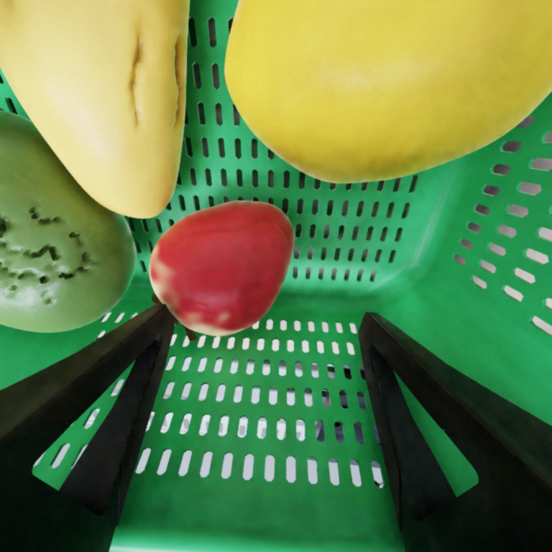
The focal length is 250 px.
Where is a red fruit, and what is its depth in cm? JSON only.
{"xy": [234, 254], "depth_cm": 8.4}
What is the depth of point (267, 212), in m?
0.09
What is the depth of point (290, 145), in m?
0.06
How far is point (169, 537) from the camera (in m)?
0.07
